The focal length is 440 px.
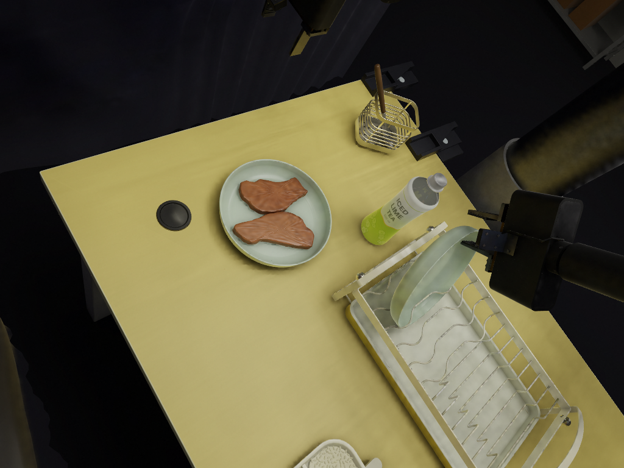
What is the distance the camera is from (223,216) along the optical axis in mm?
732

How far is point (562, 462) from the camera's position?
0.659 m

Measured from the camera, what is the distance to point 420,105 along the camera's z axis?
2278 mm

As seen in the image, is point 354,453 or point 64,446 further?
point 64,446

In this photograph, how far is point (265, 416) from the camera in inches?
25.33

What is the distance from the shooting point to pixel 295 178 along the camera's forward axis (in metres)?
0.813

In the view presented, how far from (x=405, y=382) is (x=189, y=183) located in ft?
1.637

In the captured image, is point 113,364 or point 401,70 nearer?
point 401,70

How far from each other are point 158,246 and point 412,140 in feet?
1.962

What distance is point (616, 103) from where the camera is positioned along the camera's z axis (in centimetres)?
76.6

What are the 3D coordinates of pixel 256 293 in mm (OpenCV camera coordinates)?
(-90, 97, 713)

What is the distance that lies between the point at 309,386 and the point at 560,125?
0.691m

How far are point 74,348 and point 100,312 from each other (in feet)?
0.435

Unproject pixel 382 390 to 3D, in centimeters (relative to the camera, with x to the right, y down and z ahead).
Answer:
(11.9, 26.3, 73.5)

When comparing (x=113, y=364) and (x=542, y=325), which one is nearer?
(x=542, y=325)

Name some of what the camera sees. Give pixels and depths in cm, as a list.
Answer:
- white dish rack (541, 448): 72.4 cm
- spoon (379, 83): 85.9 cm
- brown meat (260, 192): 77.1 cm
- wire utensil basket (372, 138): 90.7 cm

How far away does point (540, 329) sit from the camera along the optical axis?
3.079 feet

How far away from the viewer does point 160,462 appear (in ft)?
3.938
